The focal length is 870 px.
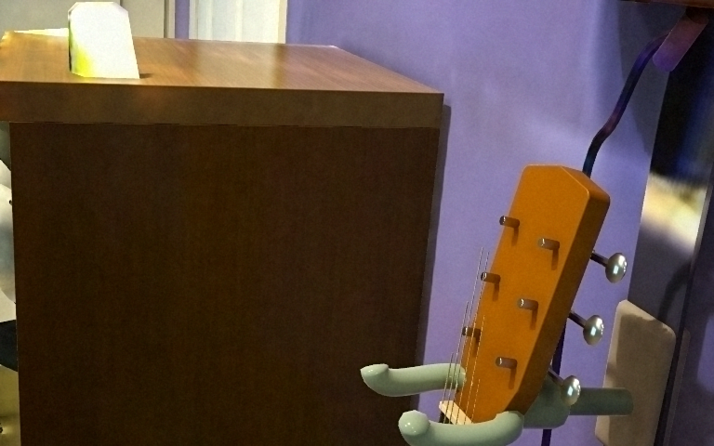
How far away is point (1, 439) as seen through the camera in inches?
42.37

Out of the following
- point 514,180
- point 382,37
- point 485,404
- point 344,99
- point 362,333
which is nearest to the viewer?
point 485,404

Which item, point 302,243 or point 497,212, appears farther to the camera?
point 302,243

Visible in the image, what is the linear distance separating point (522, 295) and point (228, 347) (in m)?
0.414

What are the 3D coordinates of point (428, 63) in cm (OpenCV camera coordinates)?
(7.3, -16.3, 88.5)

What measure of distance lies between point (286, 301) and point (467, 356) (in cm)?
33.4

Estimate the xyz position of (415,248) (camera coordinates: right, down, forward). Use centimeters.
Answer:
(5.8, 2.6, 87.0)

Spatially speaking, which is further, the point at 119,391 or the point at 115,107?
the point at 119,391

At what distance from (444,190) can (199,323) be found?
27.0 cm

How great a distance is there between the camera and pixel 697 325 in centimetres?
51.7

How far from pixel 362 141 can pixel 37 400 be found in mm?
383

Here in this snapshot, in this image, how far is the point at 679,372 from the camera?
0.523 metres

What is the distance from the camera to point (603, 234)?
0.605 m

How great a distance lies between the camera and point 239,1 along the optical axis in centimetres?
183.8

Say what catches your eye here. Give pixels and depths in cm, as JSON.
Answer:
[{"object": "acoustic guitar", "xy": [523, 342], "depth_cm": 48.8}, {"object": "small card", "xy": [97, 52], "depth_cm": 75.5}]

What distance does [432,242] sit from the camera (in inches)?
34.84

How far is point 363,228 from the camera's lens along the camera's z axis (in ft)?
2.773

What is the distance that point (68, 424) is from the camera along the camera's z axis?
0.815 metres
